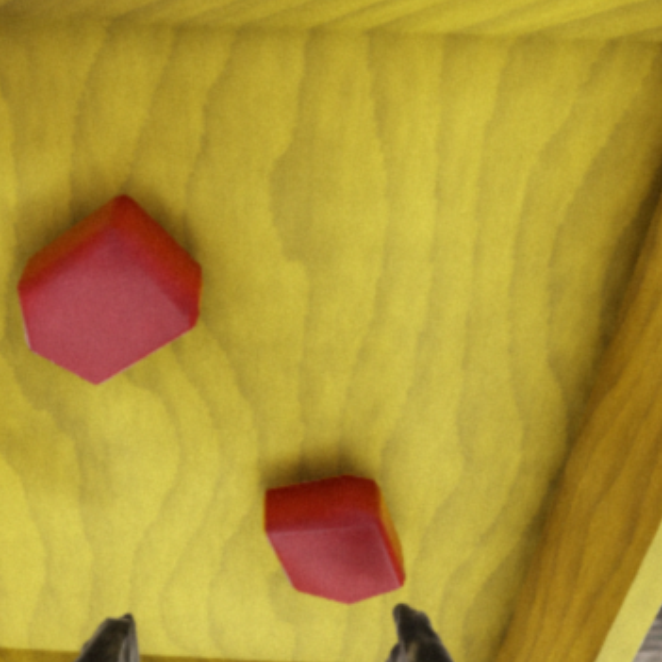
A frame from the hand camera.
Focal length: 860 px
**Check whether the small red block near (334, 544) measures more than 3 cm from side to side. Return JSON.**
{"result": false}

